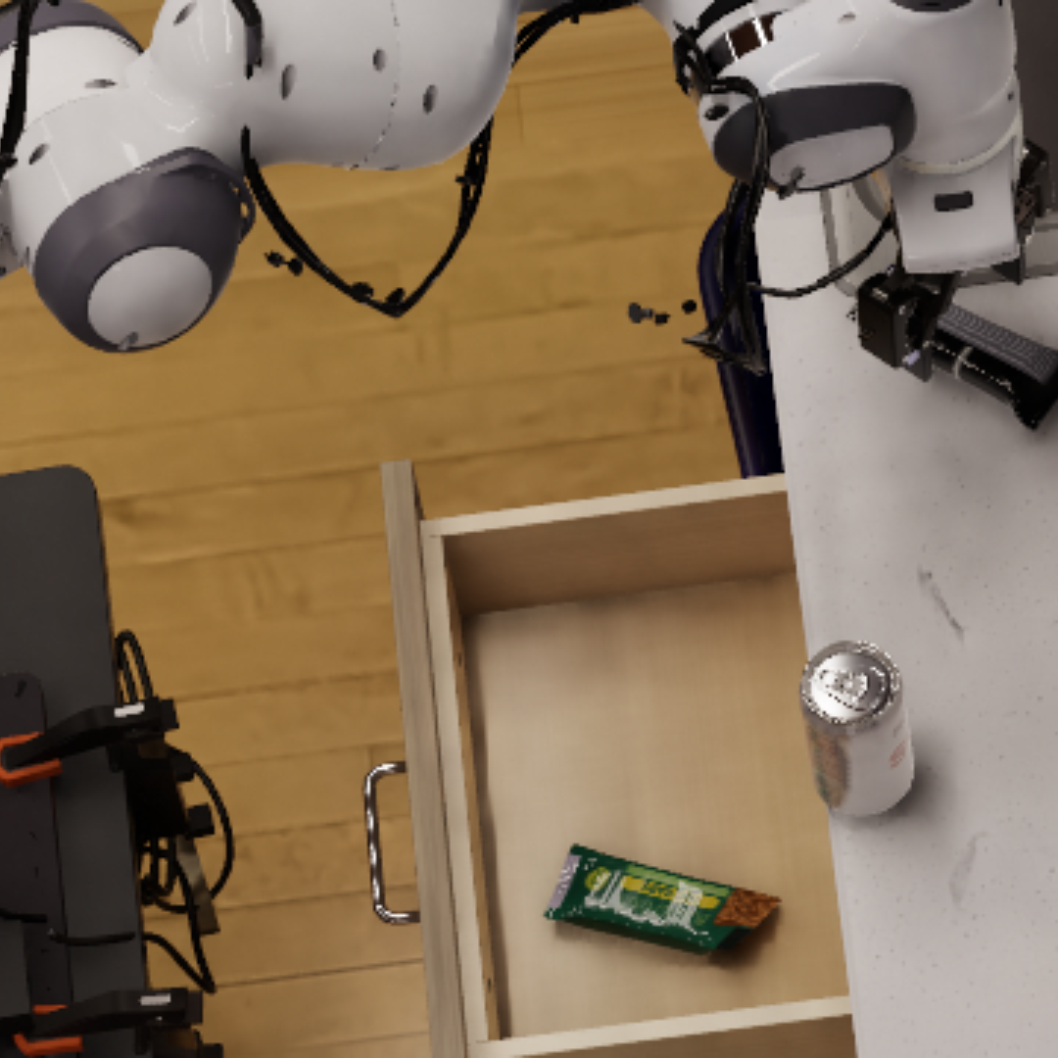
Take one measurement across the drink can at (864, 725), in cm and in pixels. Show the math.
Physical size ≈ 5.7 cm
Endpoints: (805, 734), (907, 720)
Size in pixels = √((907 − 805)² + (734 − 720)²) = 103 px
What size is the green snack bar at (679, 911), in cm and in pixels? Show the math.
Physical size ≈ 12.1 cm
Endpoints: (558, 880), (752, 931)
Size in pixels = √((752 − 558)² + (931 − 880)²) = 201 px
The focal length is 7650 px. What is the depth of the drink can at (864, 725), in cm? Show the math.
Distance = focal length × physical size / size in pixels = 7650 × 5.7 / 103 = 423.3 cm
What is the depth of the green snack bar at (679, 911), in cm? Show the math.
Distance = focal length × physical size / size in pixels = 7650 × 12.1 / 201 = 460.5 cm
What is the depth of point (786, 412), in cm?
443.5
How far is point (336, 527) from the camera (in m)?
5.45
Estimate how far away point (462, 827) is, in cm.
438.1
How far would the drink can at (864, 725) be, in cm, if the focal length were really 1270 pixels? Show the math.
Distance = focal length × physical size / size in pixels = 1270 × 5.7 / 103 = 70.3 cm
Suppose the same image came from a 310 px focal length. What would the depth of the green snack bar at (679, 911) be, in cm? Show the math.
Distance = focal length × physical size / size in pixels = 310 × 12.1 / 201 = 18.7 cm
